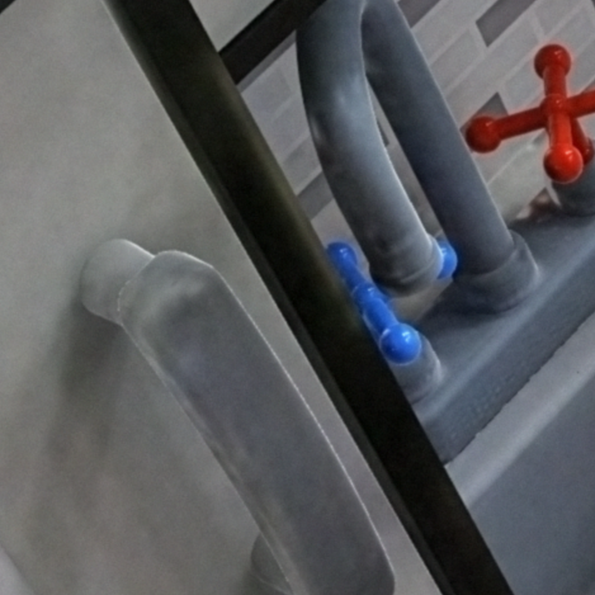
Is it the case that the red tap handle near (563, 137) is closer to the camera than the surface at (56, 381)? (Y/N)
N.
What's the camera's distance to the faucet near (355, 39)? [m]
0.788
What depth would a depth sensor at the camera report for the surface at (98, 378)? [m]
0.537
